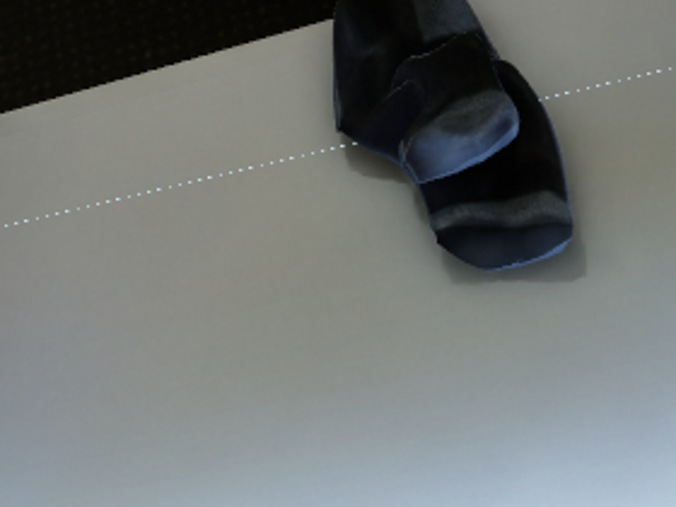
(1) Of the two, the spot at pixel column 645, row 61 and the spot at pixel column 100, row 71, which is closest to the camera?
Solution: The spot at pixel column 645, row 61.
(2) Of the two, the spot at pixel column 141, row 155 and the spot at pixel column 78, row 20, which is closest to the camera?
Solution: The spot at pixel column 141, row 155.
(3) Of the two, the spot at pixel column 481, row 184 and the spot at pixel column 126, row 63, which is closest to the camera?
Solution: The spot at pixel column 481, row 184.
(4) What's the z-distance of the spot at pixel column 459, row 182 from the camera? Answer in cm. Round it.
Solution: ~52 cm.
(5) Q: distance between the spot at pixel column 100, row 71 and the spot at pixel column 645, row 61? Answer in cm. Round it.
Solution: ~117 cm.
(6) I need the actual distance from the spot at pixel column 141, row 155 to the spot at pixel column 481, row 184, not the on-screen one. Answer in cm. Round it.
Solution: ~20 cm.
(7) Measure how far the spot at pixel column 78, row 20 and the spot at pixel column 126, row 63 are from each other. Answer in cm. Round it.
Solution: ~14 cm.
